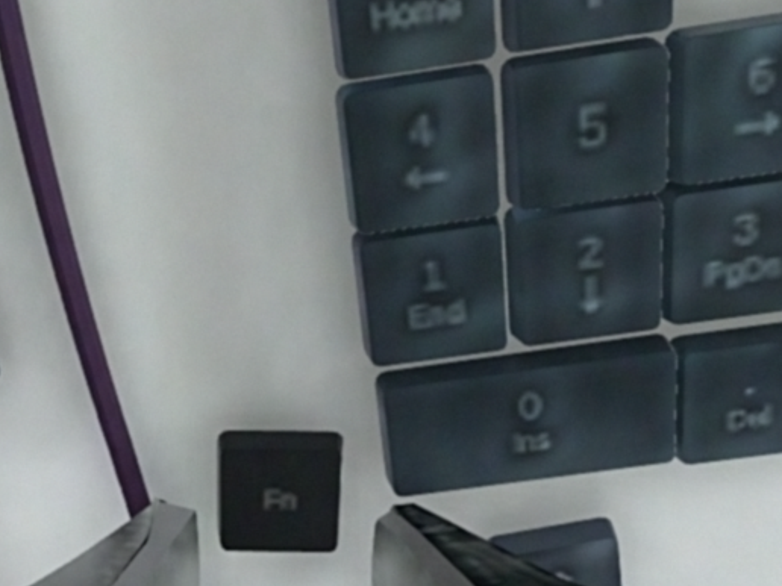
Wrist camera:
How long is a straight line from the fingertips to the black keycap @ [285, 483]?
1.2 centimeters

What is the remaining forward travel for the fingers to reach the surface at [566, 276]?
(A) 3.7 centimeters
(B) 1.7 centimeters
B

Need depth of the surface at [493, 123] from the camera.
(A) 19.0 centimeters
(B) 9.9 centimeters
B

Left or right of the claw is the surface at [566, 276]?
(A) left
(B) right
B

